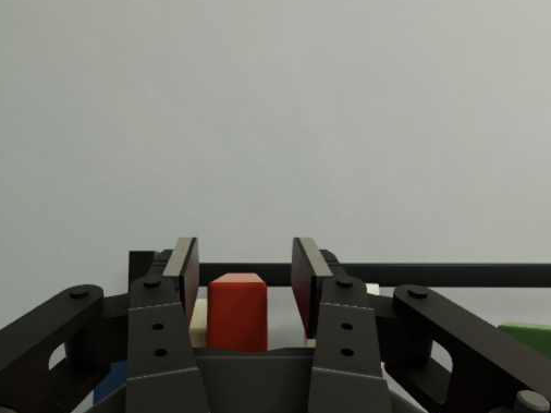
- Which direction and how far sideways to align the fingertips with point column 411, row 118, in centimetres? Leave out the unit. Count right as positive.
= 16.5
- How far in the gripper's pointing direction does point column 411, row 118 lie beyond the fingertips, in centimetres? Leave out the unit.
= 26.1
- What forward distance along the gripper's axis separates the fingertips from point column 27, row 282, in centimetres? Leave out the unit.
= 21.5
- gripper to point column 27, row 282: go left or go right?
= left
